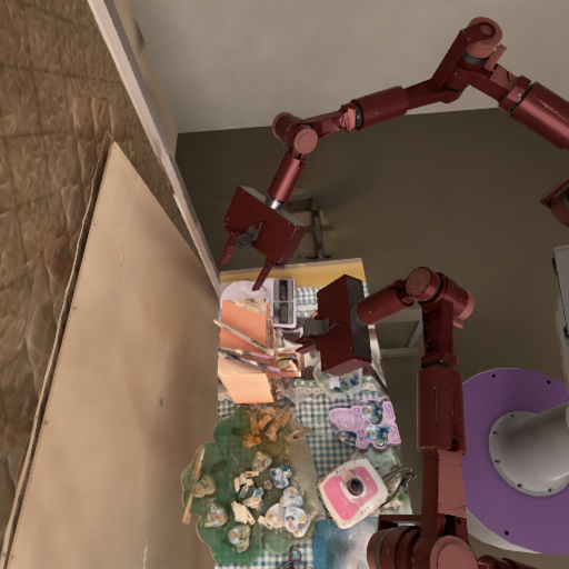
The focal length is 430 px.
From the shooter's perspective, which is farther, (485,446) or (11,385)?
(485,446)

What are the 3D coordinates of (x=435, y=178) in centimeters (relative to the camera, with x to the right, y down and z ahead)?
(81.9, -57.7, 236.2)

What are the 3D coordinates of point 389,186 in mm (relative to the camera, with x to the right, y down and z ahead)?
(570, -534, 2358)

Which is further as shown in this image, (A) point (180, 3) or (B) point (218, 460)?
(A) point (180, 3)

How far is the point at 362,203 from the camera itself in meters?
2.312

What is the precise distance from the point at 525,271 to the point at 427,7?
1.345 metres

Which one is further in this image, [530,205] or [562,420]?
[530,205]

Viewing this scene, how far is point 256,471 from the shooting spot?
1.019 m

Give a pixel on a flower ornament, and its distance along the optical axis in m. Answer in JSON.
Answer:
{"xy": [211, 520], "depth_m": 0.978}

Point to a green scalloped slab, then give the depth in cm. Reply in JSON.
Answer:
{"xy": [218, 462], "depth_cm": 104.2}

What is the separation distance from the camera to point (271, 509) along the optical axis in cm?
97.2

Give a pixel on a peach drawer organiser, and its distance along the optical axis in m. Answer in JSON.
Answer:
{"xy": [252, 397], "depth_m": 1.063}

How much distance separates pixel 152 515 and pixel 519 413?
1.172 metres

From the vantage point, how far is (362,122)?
2.807 ft

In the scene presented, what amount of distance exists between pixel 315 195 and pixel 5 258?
1804 mm

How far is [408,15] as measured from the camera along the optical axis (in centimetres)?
210.8

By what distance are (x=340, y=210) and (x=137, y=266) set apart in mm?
1357

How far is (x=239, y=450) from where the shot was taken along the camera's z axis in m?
1.052

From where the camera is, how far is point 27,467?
2.504 ft

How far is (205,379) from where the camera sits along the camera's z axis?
5.163 ft
